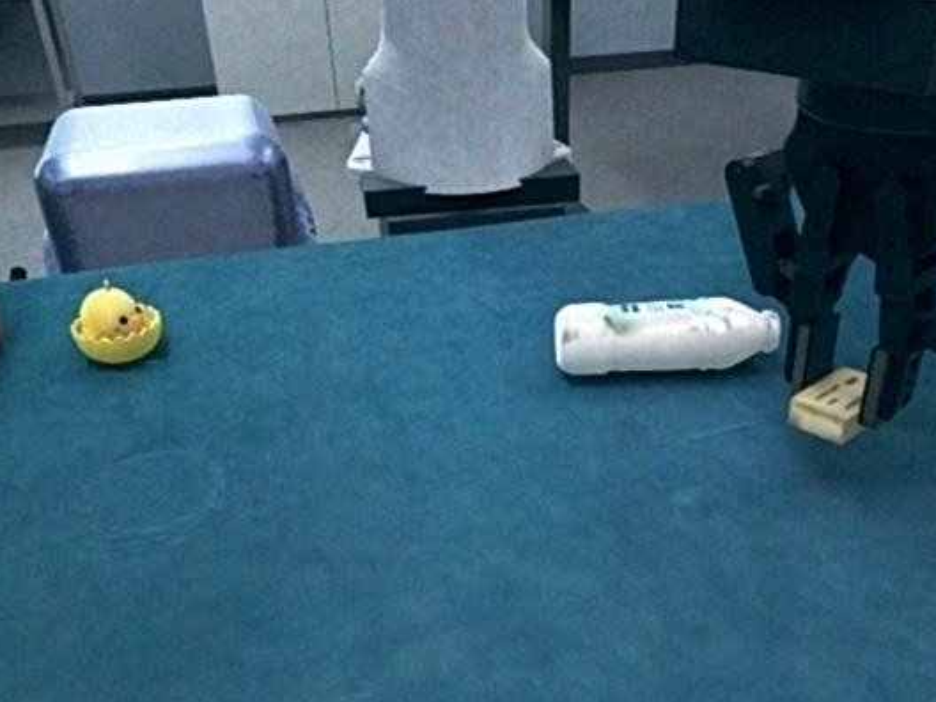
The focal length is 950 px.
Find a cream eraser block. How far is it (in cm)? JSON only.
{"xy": [826, 413], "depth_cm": 39.9}
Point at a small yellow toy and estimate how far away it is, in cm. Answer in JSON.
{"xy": [117, 321], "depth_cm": 52.1}
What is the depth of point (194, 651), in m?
0.345
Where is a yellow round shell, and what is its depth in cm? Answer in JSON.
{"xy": [137, 343], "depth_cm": 52.4}
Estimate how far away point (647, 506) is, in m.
0.416
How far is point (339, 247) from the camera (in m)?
0.679
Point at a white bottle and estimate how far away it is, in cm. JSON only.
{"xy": [734, 334], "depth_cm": 49.5}
